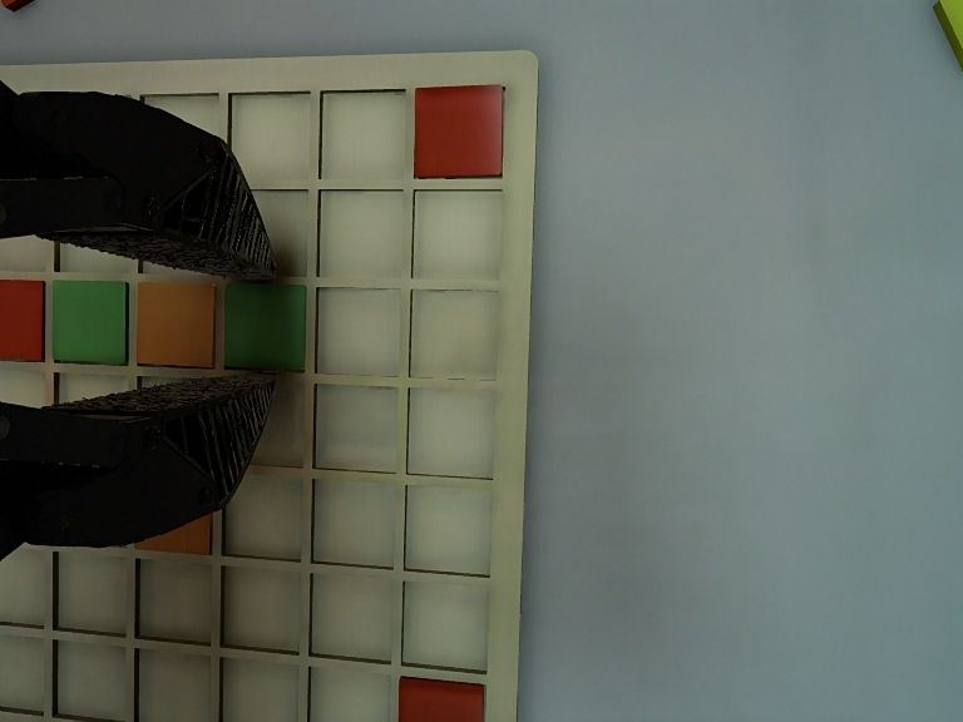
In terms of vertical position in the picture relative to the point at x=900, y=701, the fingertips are further up.
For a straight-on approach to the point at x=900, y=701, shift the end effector 184 mm right and 104 mm down.
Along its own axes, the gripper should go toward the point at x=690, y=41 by 126 mm right and 80 mm up.
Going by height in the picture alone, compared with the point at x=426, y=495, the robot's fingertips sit higher.
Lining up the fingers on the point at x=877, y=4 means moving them 174 mm right and 87 mm up.
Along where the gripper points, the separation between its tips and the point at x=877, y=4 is 7 mm.
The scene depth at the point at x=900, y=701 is 183 mm.
